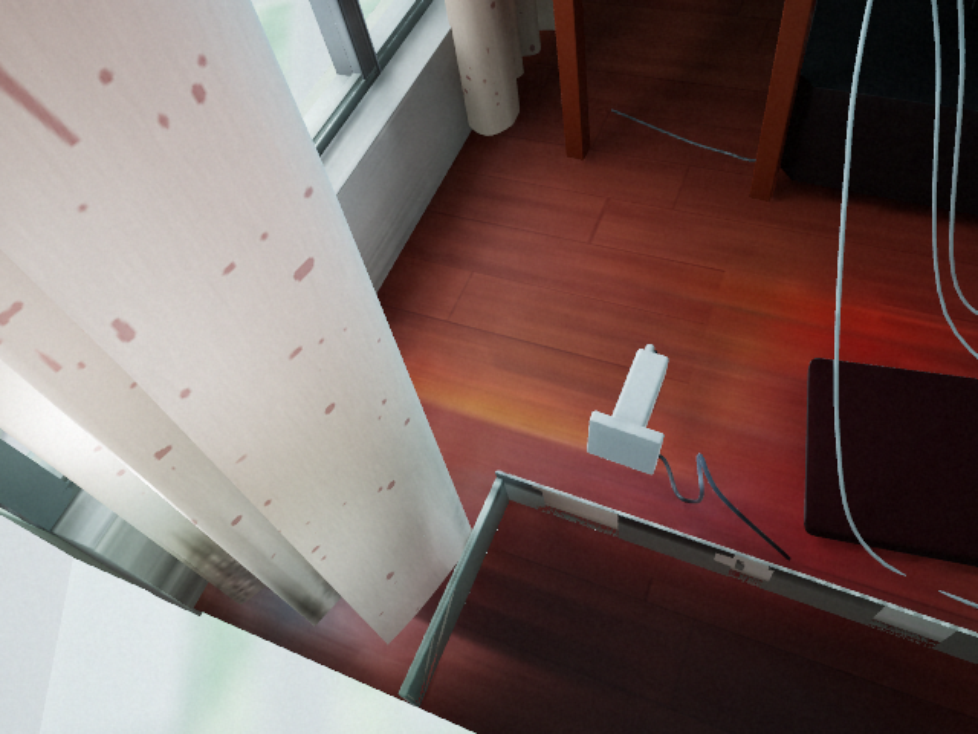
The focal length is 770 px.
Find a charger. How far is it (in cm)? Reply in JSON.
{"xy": [645, 384], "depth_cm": 92.0}
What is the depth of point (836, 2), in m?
1.371
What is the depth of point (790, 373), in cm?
126.7
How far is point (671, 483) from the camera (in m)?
1.164
